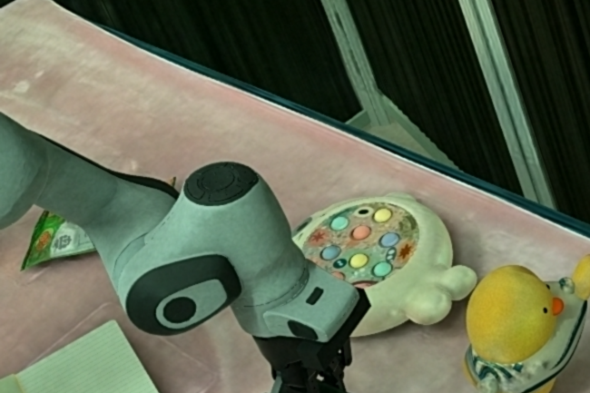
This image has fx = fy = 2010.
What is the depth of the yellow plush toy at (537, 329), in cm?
207.9
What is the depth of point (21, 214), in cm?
181.0
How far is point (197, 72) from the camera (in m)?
2.771
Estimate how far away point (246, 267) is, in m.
1.925
